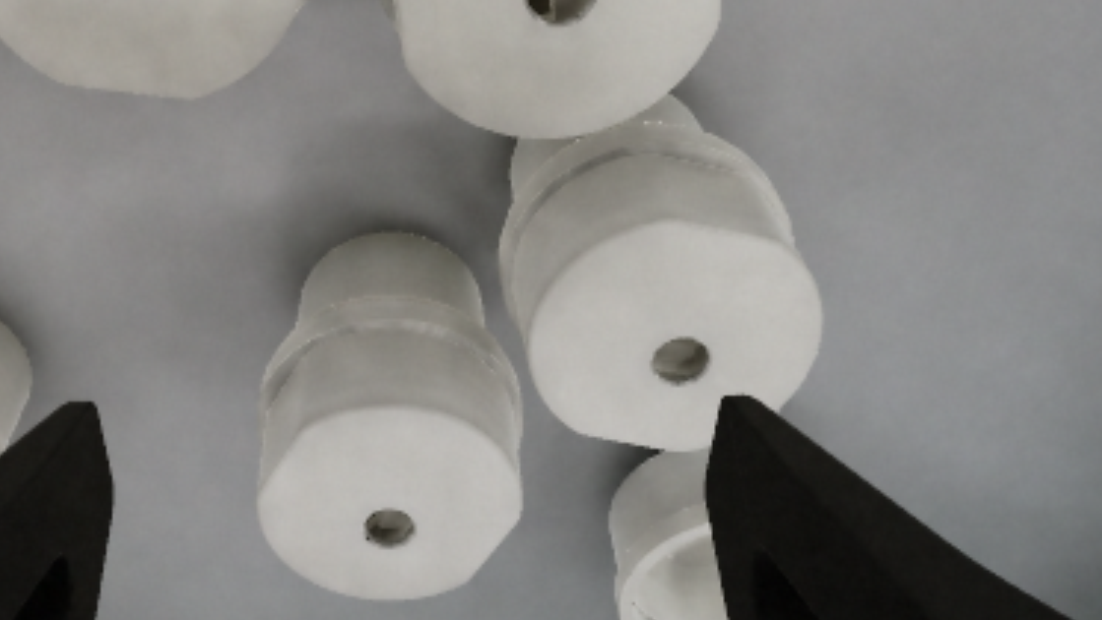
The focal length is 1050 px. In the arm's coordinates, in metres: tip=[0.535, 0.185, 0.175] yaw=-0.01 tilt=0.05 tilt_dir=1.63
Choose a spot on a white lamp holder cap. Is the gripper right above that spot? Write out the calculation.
White lamp holder cap: pixel (704, 252)
Going straight down, the gripper lands at: (404, 55)
Offset right in the image ≈ 0.043 m
Offset up in the image ≈ -0.007 m
Image right, in the arm's axes = (cos(yaw), sin(yaw)) = (cos(-0.01), sin(-0.01)) = (1.000, -0.010)
Image up, in the arm's axes = (-sin(yaw), cos(yaw)) = (0.010, 1.000)
Move = offset right · image right + offset up · image up = 0.043 · (1.000, -0.010) + (-0.007) · (0.010, 1.000) = (0.043, -0.007) m
Target = tip + move = (0.535, 0.185) + (0.043, -0.007) = (0.578, 0.178) m
Length of the move = √(0.043² + (-0.007)²) = 0.044 m
Lined up (within 0.02 m)? 0.044 ≥ 0.02, so no
